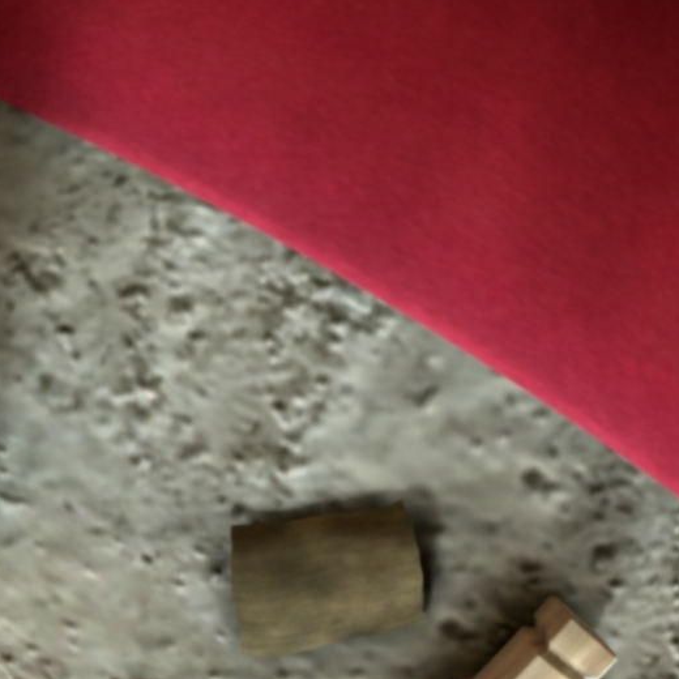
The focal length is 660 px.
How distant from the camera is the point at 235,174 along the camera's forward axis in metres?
0.22

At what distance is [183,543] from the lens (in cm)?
22.0

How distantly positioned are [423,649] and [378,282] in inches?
5.09

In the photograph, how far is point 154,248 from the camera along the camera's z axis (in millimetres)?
227

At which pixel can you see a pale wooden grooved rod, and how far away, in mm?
(546, 667), 185 mm

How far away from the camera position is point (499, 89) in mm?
220

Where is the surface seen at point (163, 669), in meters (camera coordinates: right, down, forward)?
(-0.065, 0.122, 0.216)

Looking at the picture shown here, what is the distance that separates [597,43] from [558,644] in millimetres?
213

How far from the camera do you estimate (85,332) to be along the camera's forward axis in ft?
0.74

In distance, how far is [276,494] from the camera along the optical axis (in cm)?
21.9

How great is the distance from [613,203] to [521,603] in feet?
0.47

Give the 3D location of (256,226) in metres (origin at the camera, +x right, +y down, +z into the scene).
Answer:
(-0.028, -0.039, 0.224)

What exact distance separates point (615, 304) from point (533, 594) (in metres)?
0.10

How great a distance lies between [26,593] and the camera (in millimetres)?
221

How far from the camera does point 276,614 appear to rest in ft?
0.68
